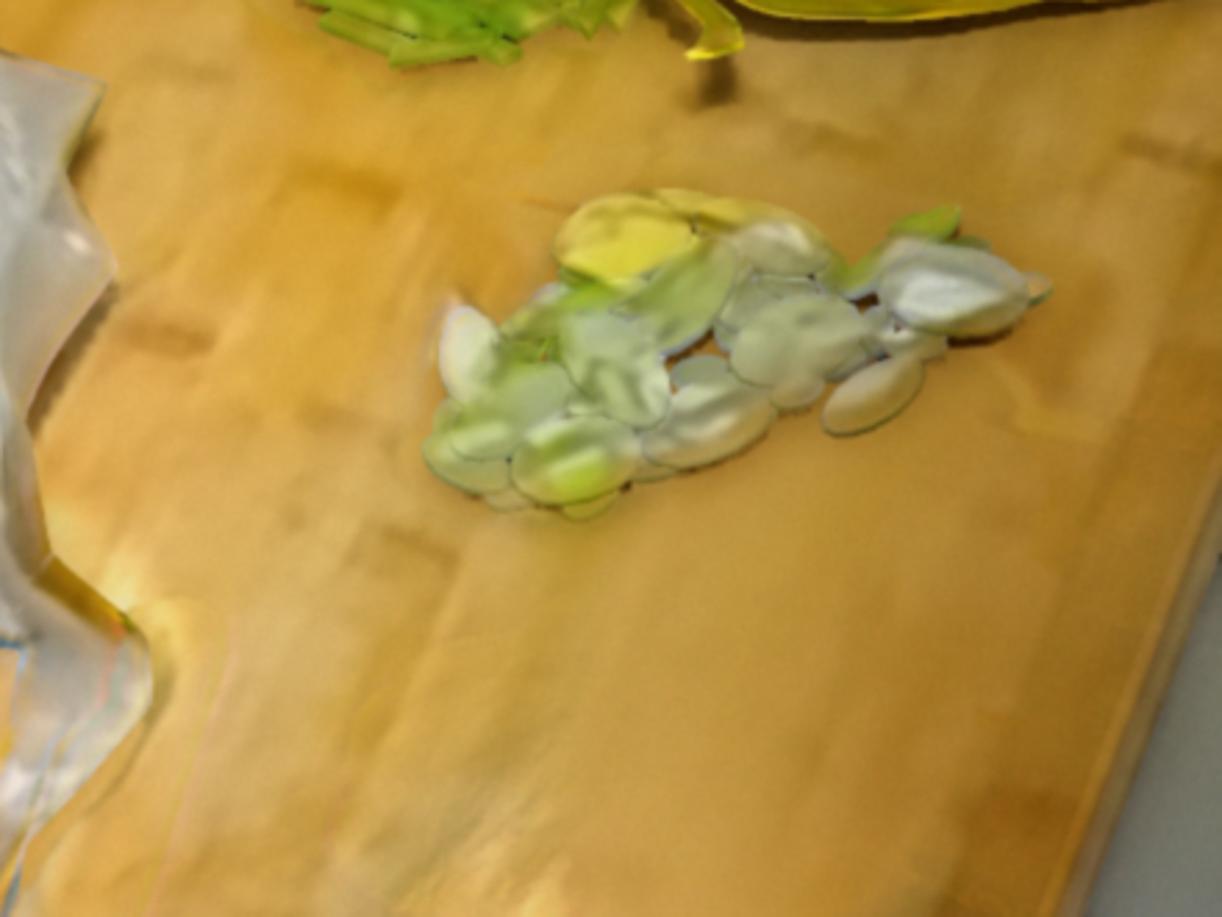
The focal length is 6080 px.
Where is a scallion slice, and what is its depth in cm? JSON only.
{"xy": [887, 398], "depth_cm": 116.2}
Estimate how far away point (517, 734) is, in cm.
113.2
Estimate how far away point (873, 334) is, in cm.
117.0
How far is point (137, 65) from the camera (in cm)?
124.7
